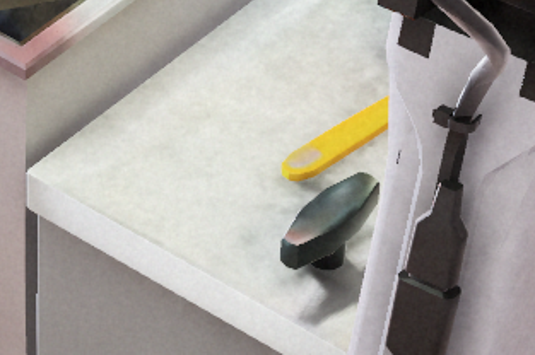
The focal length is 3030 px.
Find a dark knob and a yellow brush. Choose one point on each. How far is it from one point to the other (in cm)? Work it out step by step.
Dark knob: pixel (361, 193), depth ~ 128.6 cm
Yellow brush: pixel (366, 127), depth ~ 135.8 cm
Gap in the image plane ~ 2.8 cm
Depth gap = 135.8 - 128.6 = 7.2 cm
Straight-line distance = sqrt(gap in the image plane**2 + depth gap**2) = sqrt(2.8**2 + 7.2**2) = 7.7 cm
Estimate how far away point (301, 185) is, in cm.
133.3
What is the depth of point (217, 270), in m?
1.288
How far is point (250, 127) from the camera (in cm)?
136.2
